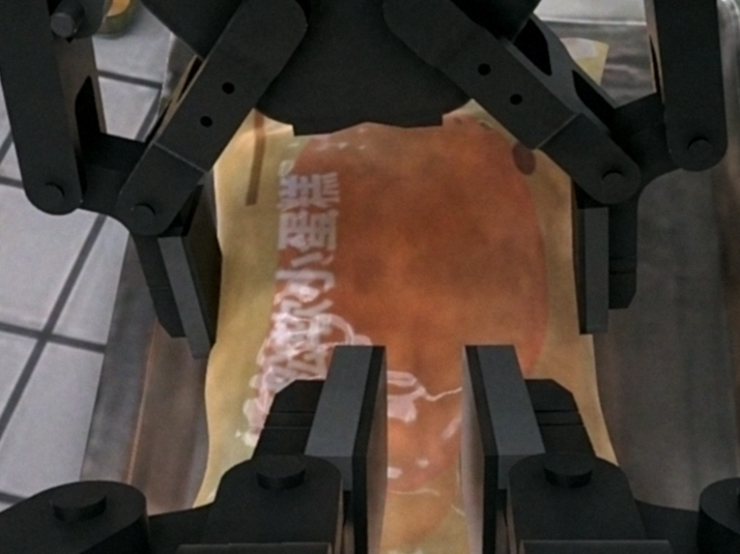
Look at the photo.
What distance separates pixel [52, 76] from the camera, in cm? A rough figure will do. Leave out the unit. 24
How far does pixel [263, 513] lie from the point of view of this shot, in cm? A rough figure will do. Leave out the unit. 11
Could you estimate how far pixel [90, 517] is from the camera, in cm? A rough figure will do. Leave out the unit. 11
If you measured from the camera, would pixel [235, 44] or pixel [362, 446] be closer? pixel [362, 446]
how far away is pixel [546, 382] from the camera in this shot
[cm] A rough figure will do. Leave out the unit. 15
